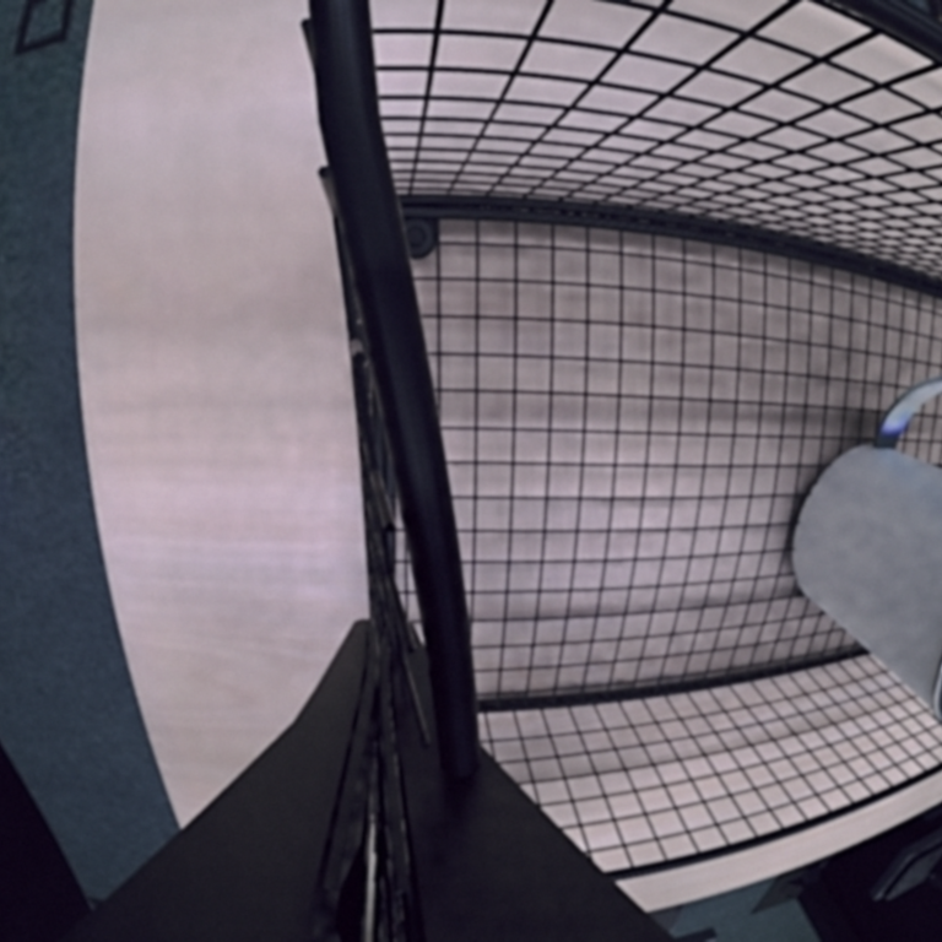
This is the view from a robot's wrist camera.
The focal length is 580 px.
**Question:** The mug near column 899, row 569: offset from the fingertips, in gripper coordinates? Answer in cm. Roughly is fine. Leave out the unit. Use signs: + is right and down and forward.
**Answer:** (+18, +3, +4)

